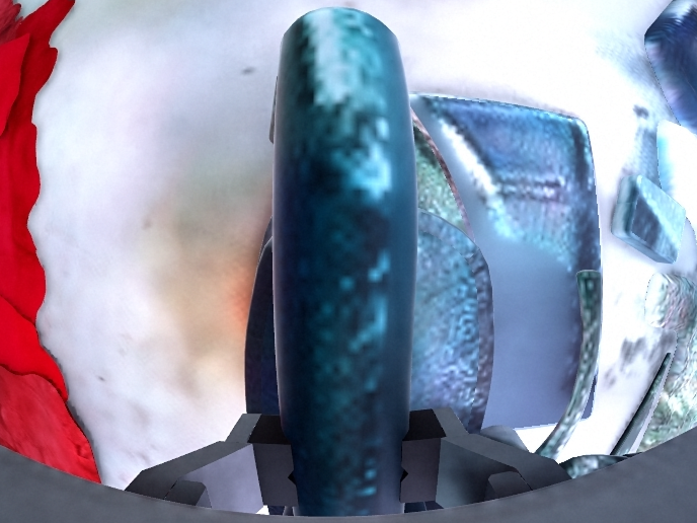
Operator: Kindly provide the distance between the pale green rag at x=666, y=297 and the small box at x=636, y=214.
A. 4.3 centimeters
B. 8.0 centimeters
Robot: B.
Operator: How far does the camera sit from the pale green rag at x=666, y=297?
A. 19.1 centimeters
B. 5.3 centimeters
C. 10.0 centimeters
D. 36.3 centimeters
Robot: A.
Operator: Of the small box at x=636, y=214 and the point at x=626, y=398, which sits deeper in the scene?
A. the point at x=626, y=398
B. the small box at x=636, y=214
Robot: A.
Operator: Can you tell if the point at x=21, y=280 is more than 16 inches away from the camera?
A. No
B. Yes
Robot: A.
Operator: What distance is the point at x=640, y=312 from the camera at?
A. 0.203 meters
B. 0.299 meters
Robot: A.
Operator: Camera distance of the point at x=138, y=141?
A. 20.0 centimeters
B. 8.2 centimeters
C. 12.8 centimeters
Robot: A.
